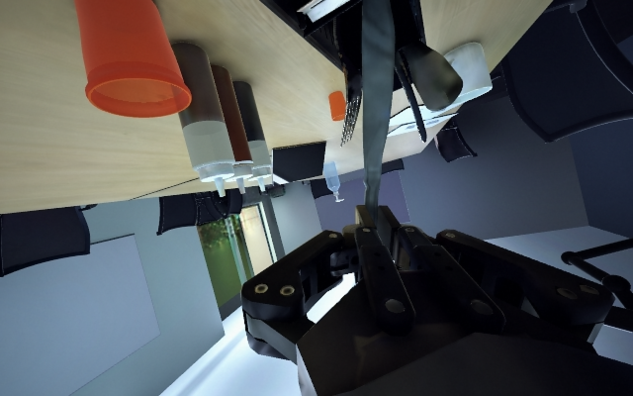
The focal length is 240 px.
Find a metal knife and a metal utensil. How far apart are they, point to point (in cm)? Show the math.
Metal knife: at (383, 69), depth ≈ 14.8 cm
Metal utensil: at (436, 77), depth ≈ 14.4 cm
Difference across the image ≈ 3.2 cm
Depth difference = 14.8 − 14.4 = 0.4 cm
Total distance = √(difference across the image² + depth difference²) = √(3.2² + 0.4²) = 3.2 cm
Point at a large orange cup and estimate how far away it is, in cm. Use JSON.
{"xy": [128, 51], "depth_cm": 17.8}
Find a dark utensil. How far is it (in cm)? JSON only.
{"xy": [350, 71], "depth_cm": 18.6}
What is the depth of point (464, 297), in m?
0.073
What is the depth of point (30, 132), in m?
0.363
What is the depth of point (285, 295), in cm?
8.0
